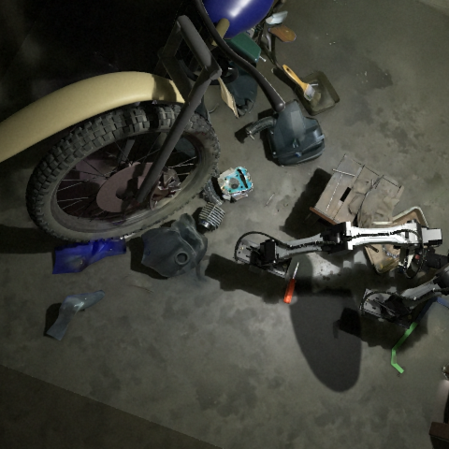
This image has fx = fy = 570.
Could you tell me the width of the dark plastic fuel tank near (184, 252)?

0.27 m

